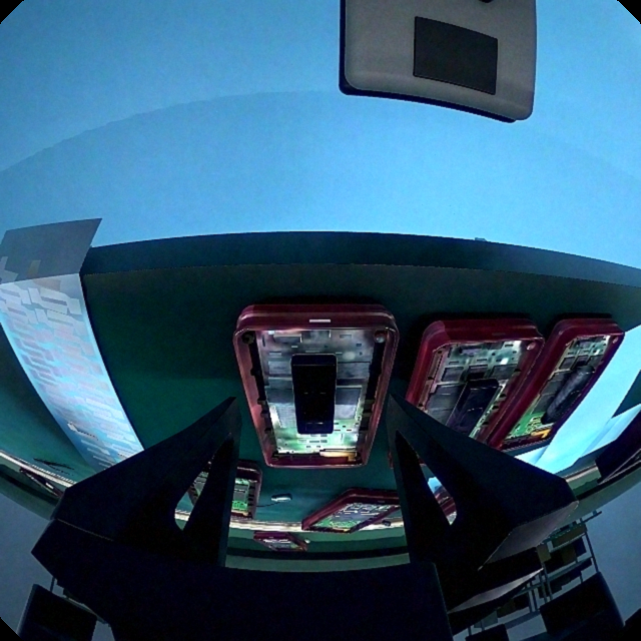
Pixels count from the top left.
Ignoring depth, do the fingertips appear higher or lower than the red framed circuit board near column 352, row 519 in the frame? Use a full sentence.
In the frame, the fingertips appear higher than the red framed circuit board near column 352, row 519.
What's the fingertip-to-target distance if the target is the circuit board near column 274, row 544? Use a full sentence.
The Euclidean distance from the gripper fingertips to the circuit board near column 274, row 544 is 0.419 m.
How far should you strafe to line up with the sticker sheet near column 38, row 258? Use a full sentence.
For the fingers to line up with the sticker sheet near column 38, row 258, the hand should shift 0.131 m left.
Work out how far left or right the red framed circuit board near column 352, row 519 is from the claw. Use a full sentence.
The left/right displacement of the red framed circuit board near column 352, row 519 relative to the tool tip is 0.034 m right.
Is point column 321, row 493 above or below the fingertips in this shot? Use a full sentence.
In the shot, point column 321, row 493 is below the fingertips.
